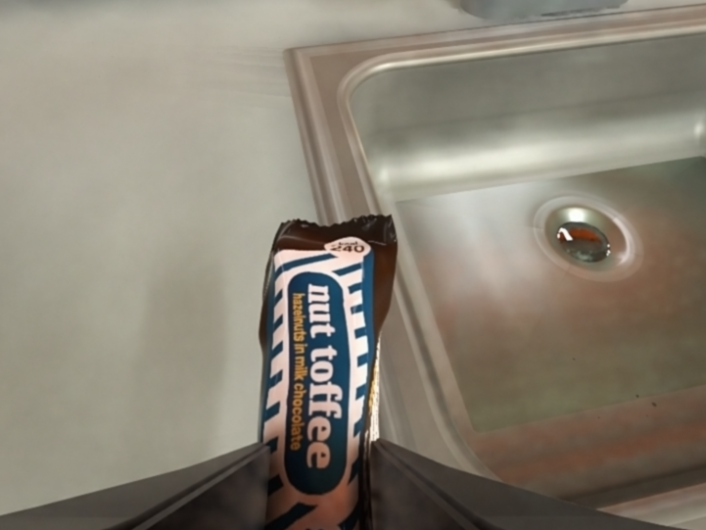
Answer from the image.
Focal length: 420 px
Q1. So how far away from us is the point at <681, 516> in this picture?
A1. 167 mm

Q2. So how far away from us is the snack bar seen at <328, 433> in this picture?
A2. 79 mm

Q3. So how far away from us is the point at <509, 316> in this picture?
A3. 332 mm

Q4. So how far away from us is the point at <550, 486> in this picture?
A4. 253 mm

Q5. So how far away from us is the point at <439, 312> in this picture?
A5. 331 mm

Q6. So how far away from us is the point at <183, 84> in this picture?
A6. 296 mm

